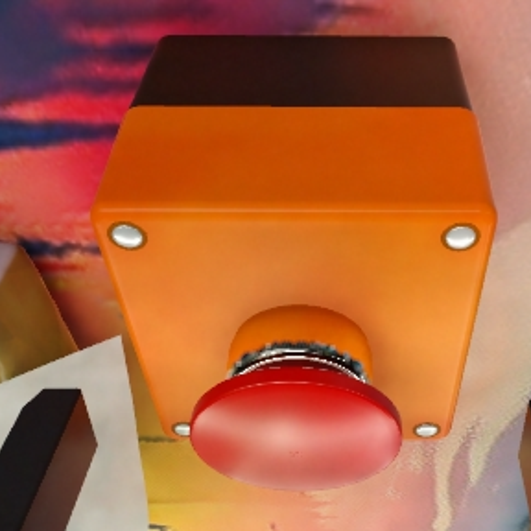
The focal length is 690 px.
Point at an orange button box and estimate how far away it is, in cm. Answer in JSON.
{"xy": [323, 314], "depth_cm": 13.3}
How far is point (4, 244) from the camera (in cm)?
20.3
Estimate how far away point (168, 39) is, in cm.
15.7
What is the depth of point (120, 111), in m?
0.18
